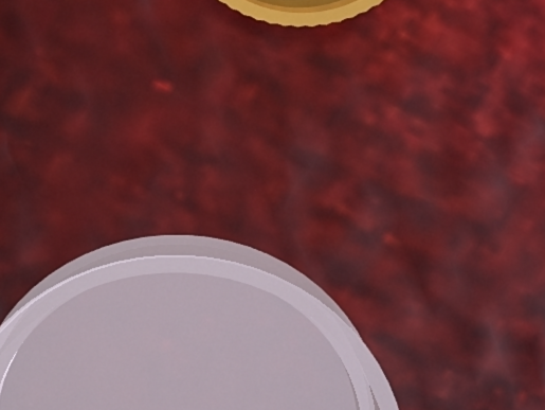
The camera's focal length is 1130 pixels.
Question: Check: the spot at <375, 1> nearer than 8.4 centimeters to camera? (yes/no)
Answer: no

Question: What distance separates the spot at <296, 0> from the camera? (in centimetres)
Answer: about 13.4 centimeters

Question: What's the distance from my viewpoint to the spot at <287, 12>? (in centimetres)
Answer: about 12.5 centimeters

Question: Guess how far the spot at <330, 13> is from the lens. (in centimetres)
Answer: about 12.5 centimeters

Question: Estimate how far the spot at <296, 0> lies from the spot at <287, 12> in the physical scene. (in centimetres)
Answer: about 1.0 centimeters

